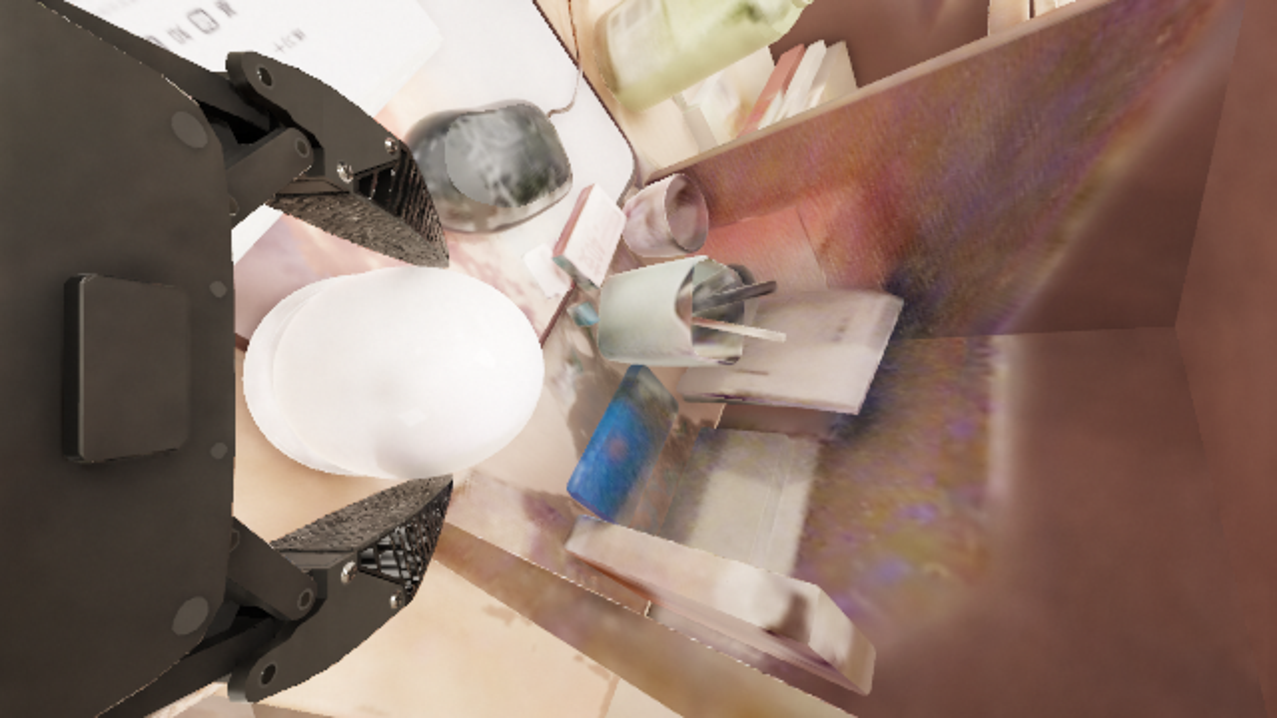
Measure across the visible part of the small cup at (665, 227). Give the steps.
True size ≈ 5.9 cm
Opposite edges: (665, 179), (665, 257)
Apparent size = 257 − 179 = 78 px
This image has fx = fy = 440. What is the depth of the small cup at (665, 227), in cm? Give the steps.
Depth = focal length × true size / apparent size = 440 × 5.9 / 78 = 33.3 cm
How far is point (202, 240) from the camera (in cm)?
6.3
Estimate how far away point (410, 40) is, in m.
0.242
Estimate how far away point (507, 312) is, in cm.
15.4
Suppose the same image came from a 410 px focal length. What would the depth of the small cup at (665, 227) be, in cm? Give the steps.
Depth = focal length × true size / apparent size = 410 × 5.9 / 78 = 31.0 cm
